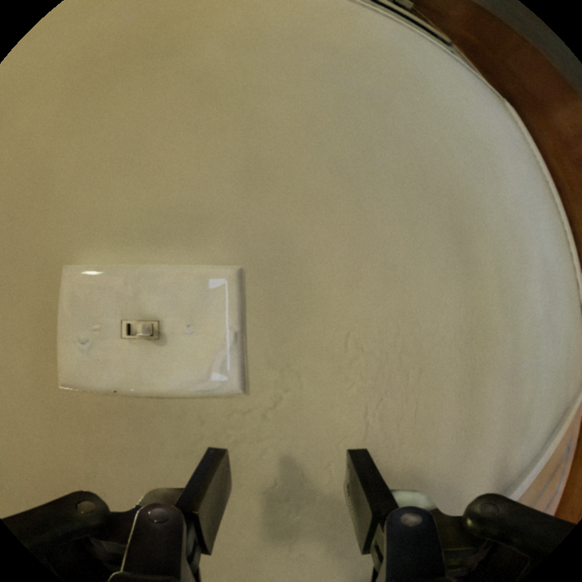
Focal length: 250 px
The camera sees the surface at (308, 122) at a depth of 20.7 centimeters.
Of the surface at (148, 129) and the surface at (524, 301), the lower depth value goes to the surface at (148, 129).
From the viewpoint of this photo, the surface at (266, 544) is 12.4 centimeters away.
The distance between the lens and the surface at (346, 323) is 17.7 centimeters.
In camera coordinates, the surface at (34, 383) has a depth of 10.2 centimeters.
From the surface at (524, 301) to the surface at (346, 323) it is 34.3 centimeters.
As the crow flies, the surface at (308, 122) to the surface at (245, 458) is 28.2 centimeters.
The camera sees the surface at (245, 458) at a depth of 13.8 centimeters.
